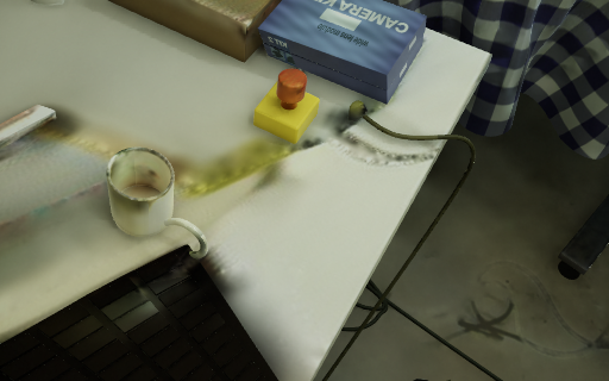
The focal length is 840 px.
- the blue carton near 320,26 z distance from camera: 121 centimeters
- point 294,107 z distance from camera: 114 centimeters
- the yellow block near 294,111 z distance from camera: 114 centimeters
- point 527,148 z distance from camera: 222 centimeters
- the mug near 132,199 z distance from camera: 97 centimeters
- point 431,276 z distance from camera: 194 centimeters
- point 88,1 camera depth: 128 centimeters
